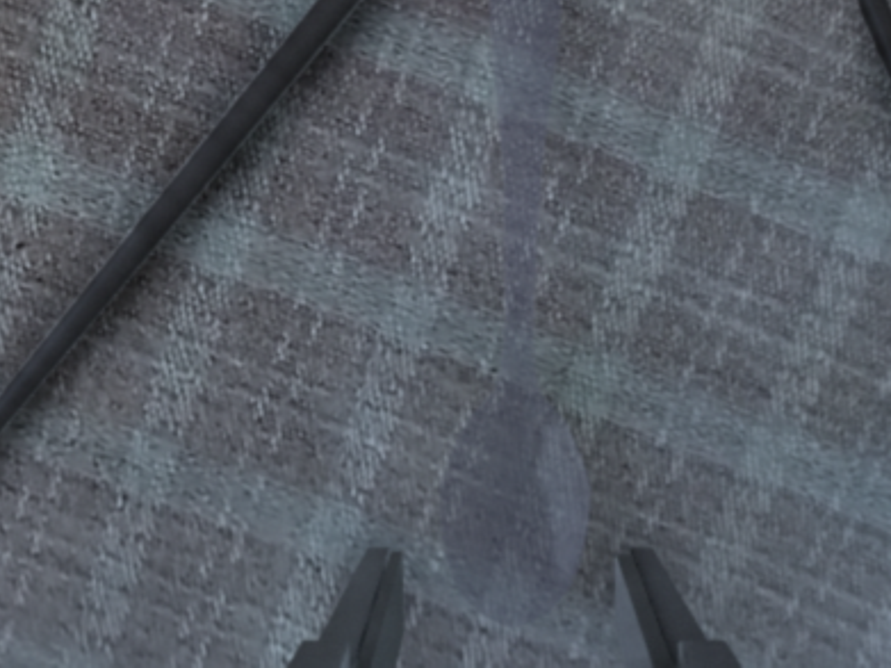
Is the black chopstick seen at [876, 3] at a distance of less than 8 inches from the tips of the gripper fingers? Return a boolean. Answer: true
wrist camera vertical offset from the gripper axis to the point at [299, 51]
Give it in inches. Use a full sentence. Answer: To line the gripper up with the point at [299, 51] in its own frame, it must move 3.9 inches up.
Please give the horizontal and the vertical move that line up the jaws with the point at [142, 240]. Give it in inches. Use a full sentence. Answer: For the TCP to aim directly at the point at [142, 240], the required in-plane correction is 2.8 inches left and 2.6 inches up.
In gripper-forward terms, how far away is the point at [142, 240] from the tips, in inches? Use a full sentence. Answer: The point at [142, 240] lies ahead of the gripper tips, along the gripper axis, by 0.4 inches.
Looking at the image, how far left or right of the fingertips is the point at [299, 51], in inches? Use a full sentence. Answer: The side-to-side move that centers the gripper on the point at [299, 51] is 1.5 inches left.
